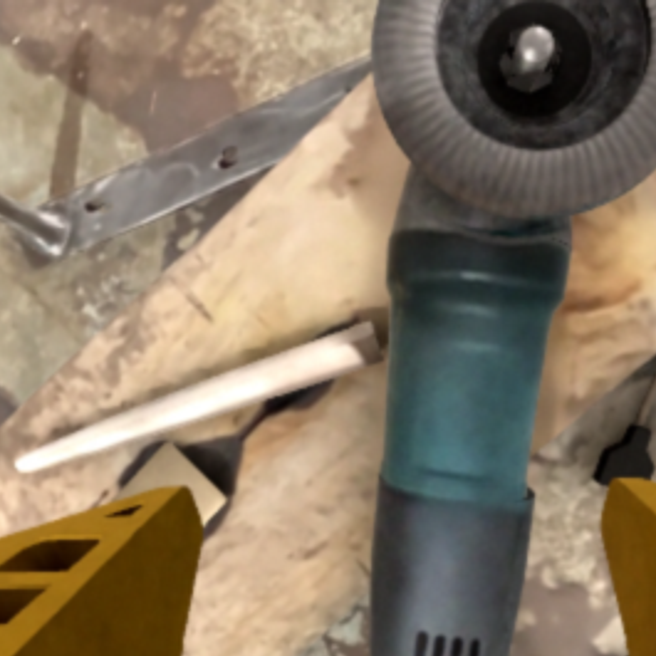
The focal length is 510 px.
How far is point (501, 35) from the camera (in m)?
0.147
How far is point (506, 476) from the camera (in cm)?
17.7
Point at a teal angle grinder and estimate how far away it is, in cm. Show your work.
Pixel: (456, 597)
Opposite edges: (379, 474), (534, 497)
Span in the image = sqrt((534 - 379)^2 + (497 - 474)^2) = 157 px
Physical span ≈ 5.9 cm
Depth = focal length * physical span / span in the image = 510 * 5.9 / 157 = 19.2 cm
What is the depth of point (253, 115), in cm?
37.3
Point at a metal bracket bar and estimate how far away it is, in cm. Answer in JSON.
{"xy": [73, 233], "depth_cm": 38.7}
